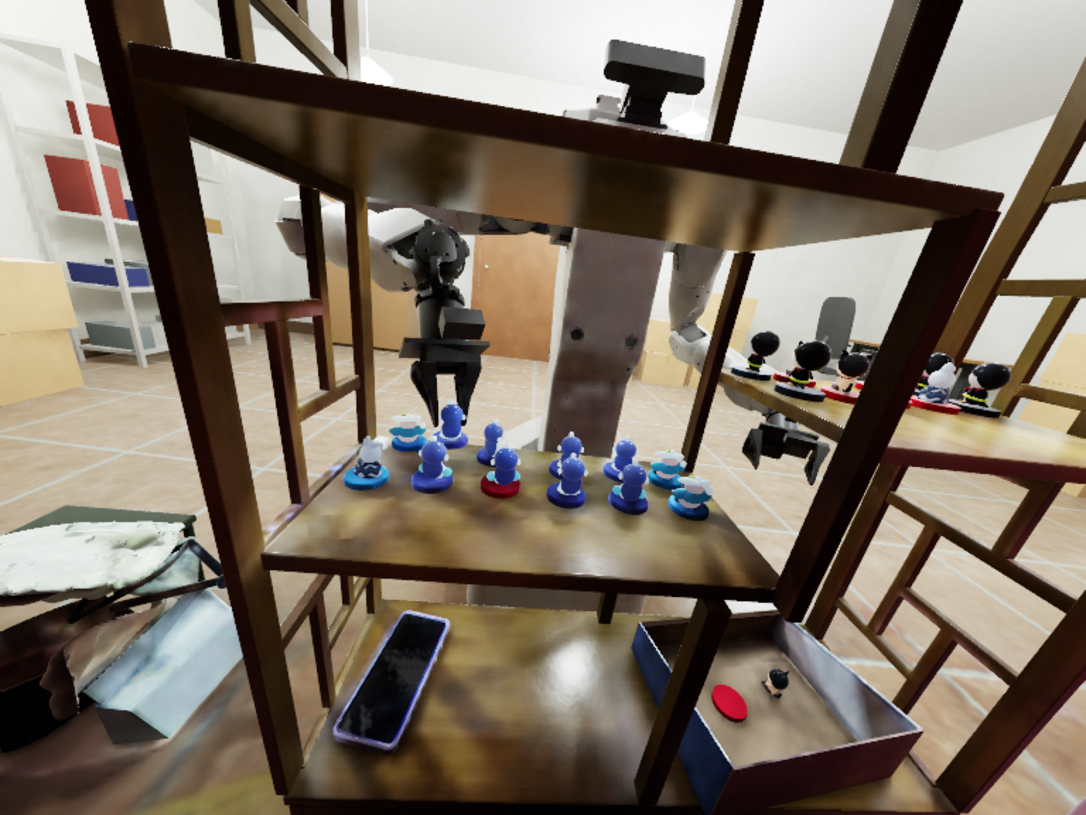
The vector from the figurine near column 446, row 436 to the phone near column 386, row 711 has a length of 35 cm.
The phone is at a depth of 44 cm.
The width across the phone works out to 8 cm.
